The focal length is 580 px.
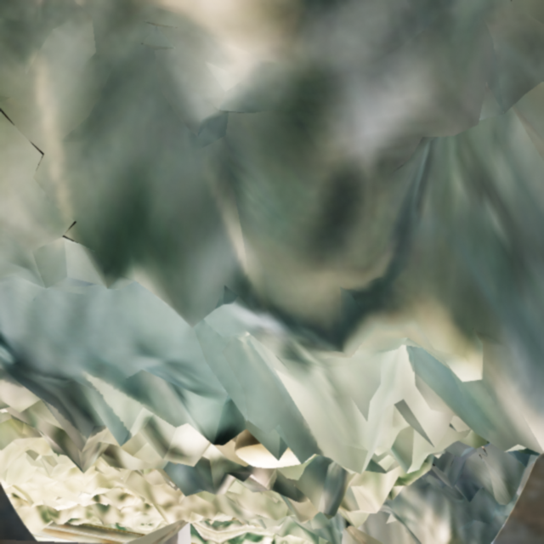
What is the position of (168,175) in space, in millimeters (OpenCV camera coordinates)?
(-19, -18, 107)

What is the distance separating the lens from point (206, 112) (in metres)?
0.102

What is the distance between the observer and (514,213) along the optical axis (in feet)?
0.374

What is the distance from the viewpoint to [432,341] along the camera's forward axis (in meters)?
0.108

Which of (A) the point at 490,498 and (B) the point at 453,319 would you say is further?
(A) the point at 490,498

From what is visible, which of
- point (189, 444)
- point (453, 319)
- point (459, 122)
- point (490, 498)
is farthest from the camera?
point (490, 498)

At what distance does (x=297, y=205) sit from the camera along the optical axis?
101 mm

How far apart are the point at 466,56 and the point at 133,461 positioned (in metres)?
0.189

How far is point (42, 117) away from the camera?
96 mm

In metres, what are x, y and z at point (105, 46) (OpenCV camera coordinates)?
(-0.026, -0.036, 0.091)

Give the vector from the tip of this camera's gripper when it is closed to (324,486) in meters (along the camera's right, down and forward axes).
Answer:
(0.021, 0.010, 0.063)

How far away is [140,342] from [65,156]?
2.18 inches

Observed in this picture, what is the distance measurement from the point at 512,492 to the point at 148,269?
0.231 metres

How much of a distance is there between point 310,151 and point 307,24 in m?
0.020

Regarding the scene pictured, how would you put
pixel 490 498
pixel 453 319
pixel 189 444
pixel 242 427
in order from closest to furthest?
pixel 453 319 → pixel 242 427 → pixel 189 444 → pixel 490 498

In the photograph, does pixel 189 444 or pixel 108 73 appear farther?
pixel 189 444

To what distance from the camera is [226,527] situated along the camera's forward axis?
23.41 inches

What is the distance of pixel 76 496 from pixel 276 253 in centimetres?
37.9

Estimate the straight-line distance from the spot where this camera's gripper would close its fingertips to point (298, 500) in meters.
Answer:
0.081

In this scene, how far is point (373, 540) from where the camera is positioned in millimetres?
126

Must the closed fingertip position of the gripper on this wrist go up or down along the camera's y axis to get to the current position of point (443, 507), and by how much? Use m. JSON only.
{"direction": "down", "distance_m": 0.065}

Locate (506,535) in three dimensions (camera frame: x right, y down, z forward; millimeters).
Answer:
(22, 25, 55)

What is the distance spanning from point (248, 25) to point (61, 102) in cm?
3.4

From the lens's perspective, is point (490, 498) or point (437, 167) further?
point (490, 498)

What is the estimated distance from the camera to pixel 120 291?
0.137 metres

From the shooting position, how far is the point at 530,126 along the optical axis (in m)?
0.115

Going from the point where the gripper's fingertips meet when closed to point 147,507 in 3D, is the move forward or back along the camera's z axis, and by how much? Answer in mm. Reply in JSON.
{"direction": "forward", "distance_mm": 357}
